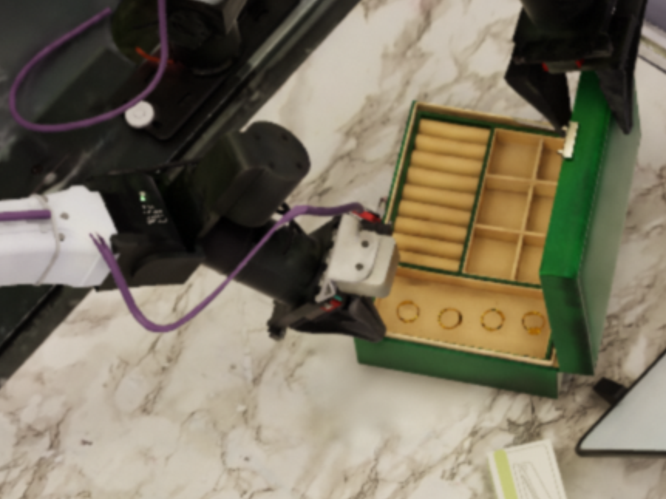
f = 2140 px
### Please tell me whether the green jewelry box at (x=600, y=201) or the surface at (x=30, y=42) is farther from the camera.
surface at (x=30, y=42)

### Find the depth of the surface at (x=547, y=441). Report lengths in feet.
5.7

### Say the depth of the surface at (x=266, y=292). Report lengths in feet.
5.5

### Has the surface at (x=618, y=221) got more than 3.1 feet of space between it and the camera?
Yes

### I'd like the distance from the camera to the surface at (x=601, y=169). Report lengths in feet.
5.3

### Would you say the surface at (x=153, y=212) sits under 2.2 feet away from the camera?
No

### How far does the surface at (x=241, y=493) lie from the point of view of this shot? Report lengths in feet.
5.8

